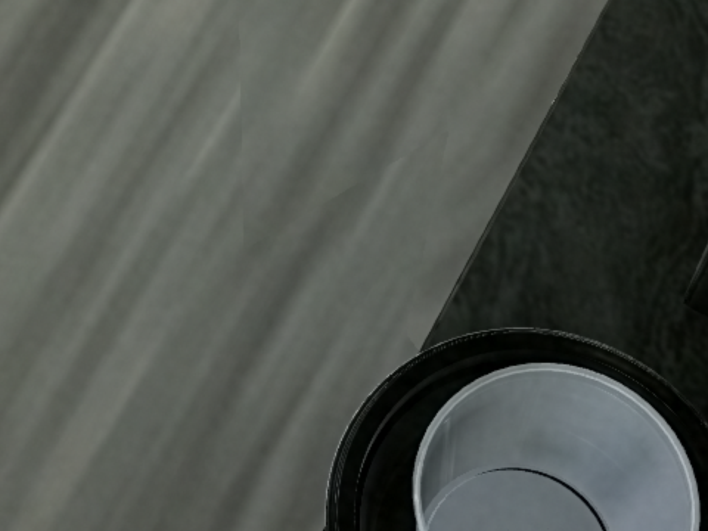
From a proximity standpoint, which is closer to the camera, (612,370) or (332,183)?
(612,370)

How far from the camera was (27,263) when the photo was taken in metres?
2.272

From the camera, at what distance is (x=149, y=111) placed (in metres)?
2.341

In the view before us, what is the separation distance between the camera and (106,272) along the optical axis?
2280 millimetres

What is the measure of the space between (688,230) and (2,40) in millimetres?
1054

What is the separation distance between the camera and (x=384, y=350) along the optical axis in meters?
2.291

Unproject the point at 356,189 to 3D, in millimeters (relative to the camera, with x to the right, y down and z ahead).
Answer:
(2, -58, 2342)

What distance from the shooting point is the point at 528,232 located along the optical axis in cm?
137.7

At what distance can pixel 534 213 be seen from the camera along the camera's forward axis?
138.1cm

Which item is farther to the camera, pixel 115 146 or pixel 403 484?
pixel 115 146

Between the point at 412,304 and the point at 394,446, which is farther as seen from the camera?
the point at 412,304

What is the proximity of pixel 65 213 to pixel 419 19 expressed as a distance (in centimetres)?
32.9

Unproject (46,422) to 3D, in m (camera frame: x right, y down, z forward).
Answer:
(-0.222, 0.113, 2.223)

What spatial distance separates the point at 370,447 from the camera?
1.283 metres

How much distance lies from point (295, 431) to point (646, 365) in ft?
2.994

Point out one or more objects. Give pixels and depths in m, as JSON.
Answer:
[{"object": "round plastic tub", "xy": [490, 528], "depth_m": 1.309}]

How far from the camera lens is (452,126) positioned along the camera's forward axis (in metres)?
2.379

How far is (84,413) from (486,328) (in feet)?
3.005
